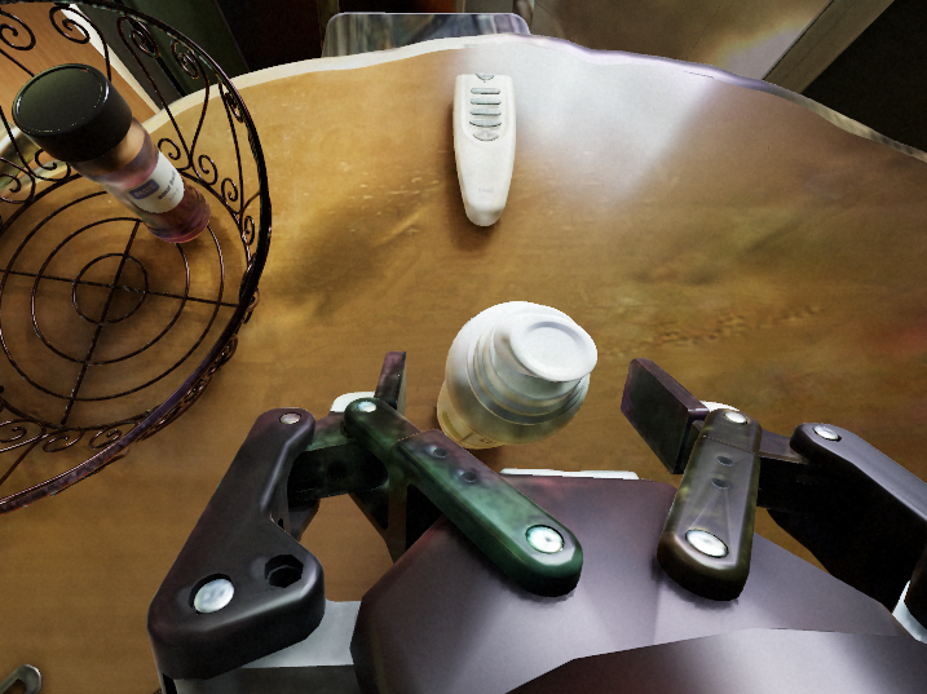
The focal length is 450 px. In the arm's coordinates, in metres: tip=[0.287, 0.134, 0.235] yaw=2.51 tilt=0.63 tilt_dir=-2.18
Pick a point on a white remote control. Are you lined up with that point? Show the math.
White remote control: at (484, 194)
Where the gripper would land if lowered vertically: (474, 406)
Gap right in the picture ≈ 0.005 m
Gap up in the picture ≈ 0.156 m
Picture right, in the arm's axes = (cos(yaw), sin(yaw)) = (cos(2.51), sin(2.51)) = (-0.807, 0.590)
Picture up, in the arm's axes = (-sin(yaw), cos(yaw)) = (-0.590, -0.807)
Move = gap right × picture right + gap up × picture up = 0.005 × (-0.807, 0.590) + 0.156 × (-0.590, -0.807) = (-0.096, -0.123) m
Target = tip + move = (0.287, 0.134) + (-0.096, -0.123) = (0.191, 0.011) m
Length of the move = √((-0.096)² + (-0.123)²) = 0.156 m
Lined up (within 0.02 m)? 0.156 ≥ 0.02, so no
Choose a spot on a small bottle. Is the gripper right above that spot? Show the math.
Small bottle: at (184, 216)
Where the gripper would land if lowered vertically: (474, 406)
Gap right in the picture ≈ -0.209 m
Gap up in the picture ≈ 0.123 m
Picture right, in the arm's axes = (cos(yaw), sin(yaw)) = (cos(2.51), sin(2.51)) = (-0.807, 0.590)
Picture up, in the arm's axes = (-sin(yaw), cos(yaw)) = (-0.590, -0.807)
Move = gap right × picture right + gap up × picture up = -0.209 × (-0.807, 0.590) + 0.123 × (-0.590, -0.807) = (0.096, -0.223) m
Target = tip + move = (0.287, 0.134) + (0.096, -0.223) = (0.383, -0.089) m
Length of the move = √(0.096² + (-0.223)²) = 0.243 m
Lined up (within 0.02 m)? 0.243 ≥ 0.02, so no
